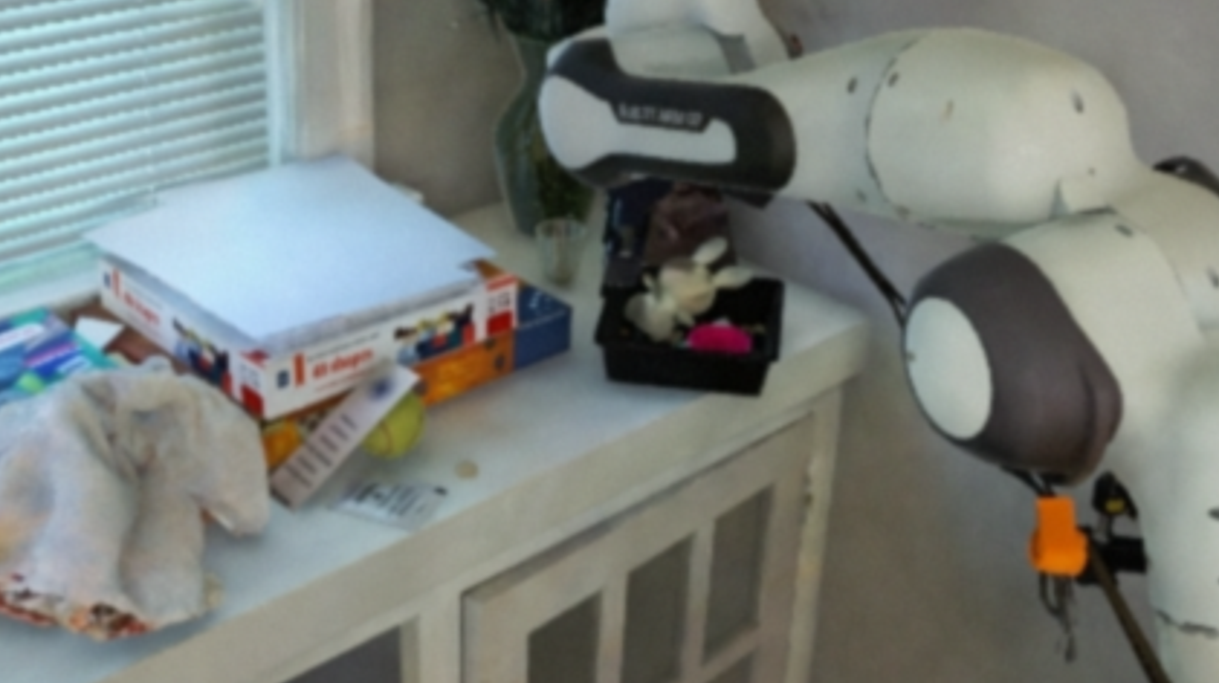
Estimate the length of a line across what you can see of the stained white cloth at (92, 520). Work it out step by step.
Real span ≈ 19.9 cm
Edges: (35, 624), (175, 373)
Span in pixels = √((175 − 35)² + (624 − 373)²) = 287 px
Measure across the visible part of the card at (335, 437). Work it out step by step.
Real span ≈ 15.0 cm
Edges: (278, 500), (402, 365)
Span in pixels = √((402 − 278)² + (500 − 365)²) = 183 px
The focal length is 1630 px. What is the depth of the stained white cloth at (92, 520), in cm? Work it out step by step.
Depth = focal length × real span / span in pixels = 1630 × 19.9 / 287 = 113.0 cm
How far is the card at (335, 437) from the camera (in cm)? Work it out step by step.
Depth = focal length × real span / span in pixels = 1630 × 15.0 / 183 = 133.6 cm
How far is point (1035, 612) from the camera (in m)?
1.637
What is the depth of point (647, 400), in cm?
149.7
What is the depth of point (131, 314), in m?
1.447
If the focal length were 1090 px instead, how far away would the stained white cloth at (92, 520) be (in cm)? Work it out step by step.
Depth = focal length × real span / span in pixels = 1090 × 19.9 / 287 = 75.6 cm
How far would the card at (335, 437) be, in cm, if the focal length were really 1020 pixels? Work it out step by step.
Depth = focal length × real span / span in pixels = 1020 × 15.0 / 183 = 83.6 cm
